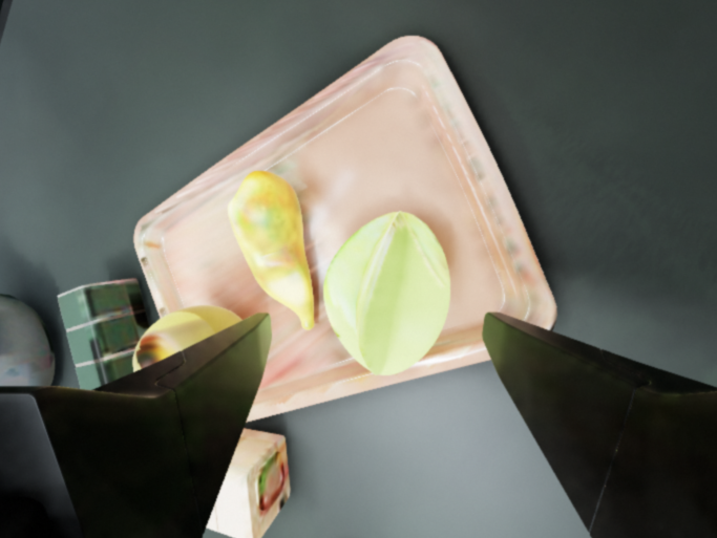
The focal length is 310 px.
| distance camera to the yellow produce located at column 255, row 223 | 14 cm |
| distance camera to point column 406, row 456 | 17 cm |
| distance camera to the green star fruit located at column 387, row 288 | 12 cm |
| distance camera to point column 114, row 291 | 21 cm |
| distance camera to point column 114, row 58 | 21 cm |
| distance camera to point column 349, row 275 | 14 cm |
